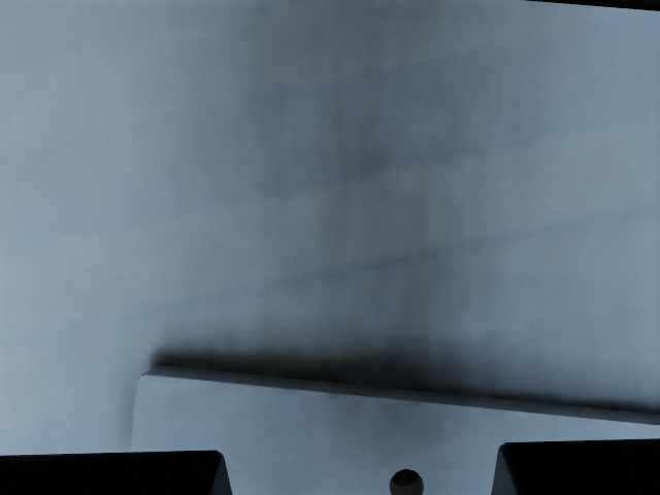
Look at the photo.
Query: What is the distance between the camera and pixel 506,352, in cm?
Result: Its depth is about 20.8 centimetres.
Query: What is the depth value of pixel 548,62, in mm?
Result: Roughly 207 millimetres from the viewpoint.
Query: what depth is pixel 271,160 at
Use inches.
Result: 8.3 inches.
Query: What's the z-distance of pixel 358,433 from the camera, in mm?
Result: It's roughly 197 millimetres from the lens.
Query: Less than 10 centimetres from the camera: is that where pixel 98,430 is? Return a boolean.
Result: false
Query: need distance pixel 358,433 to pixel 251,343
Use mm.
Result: Close to 40 millimetres.
